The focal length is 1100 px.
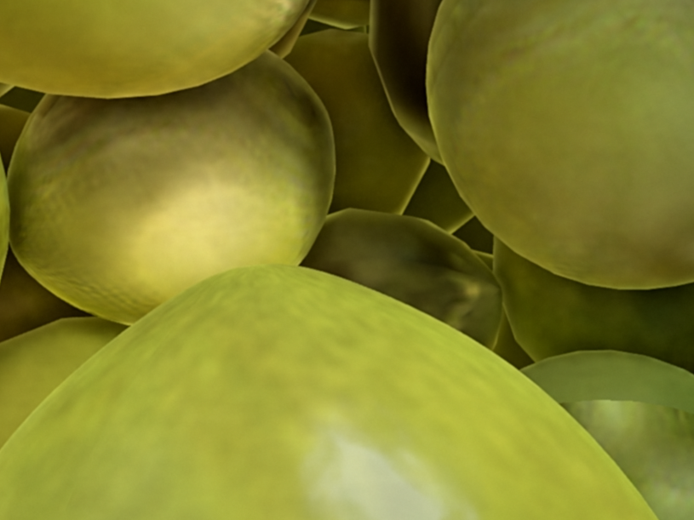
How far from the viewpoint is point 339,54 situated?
22.7 cm

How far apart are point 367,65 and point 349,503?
178 mm

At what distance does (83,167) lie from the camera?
0.540 ft

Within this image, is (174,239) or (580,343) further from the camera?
(580,343)

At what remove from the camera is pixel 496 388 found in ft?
0.218

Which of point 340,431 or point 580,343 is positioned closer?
point 340,431

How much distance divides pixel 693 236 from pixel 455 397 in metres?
0.096

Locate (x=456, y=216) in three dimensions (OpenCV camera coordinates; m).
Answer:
(0.027, -0.011, 0.275)

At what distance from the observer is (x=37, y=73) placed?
5.54 inches

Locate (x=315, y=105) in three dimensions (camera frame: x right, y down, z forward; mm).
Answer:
(-5, -26, 185)

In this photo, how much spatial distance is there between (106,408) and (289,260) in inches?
4.72

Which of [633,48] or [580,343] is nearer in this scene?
[633,48]

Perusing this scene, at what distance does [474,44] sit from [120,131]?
0.177ft

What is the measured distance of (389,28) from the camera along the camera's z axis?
0.203 metres

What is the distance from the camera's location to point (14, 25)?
13.1cm

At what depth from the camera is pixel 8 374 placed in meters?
0.177

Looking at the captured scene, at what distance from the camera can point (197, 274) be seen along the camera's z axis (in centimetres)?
17.1
